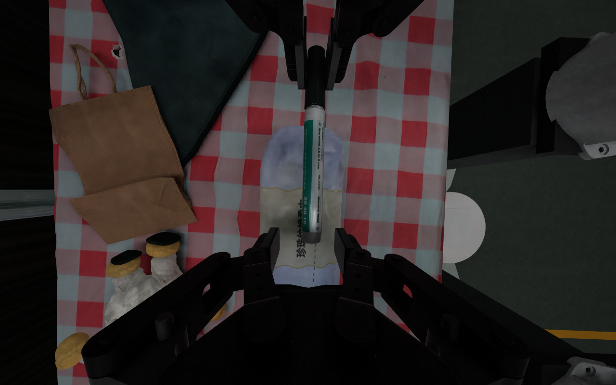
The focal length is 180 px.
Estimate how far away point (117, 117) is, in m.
0.268
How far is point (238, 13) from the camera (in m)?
0.092
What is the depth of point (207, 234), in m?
0.294
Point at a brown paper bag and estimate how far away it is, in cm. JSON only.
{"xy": [137, 142], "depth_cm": 27.4}
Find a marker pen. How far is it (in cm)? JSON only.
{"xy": [312, 133], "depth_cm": 13.5}
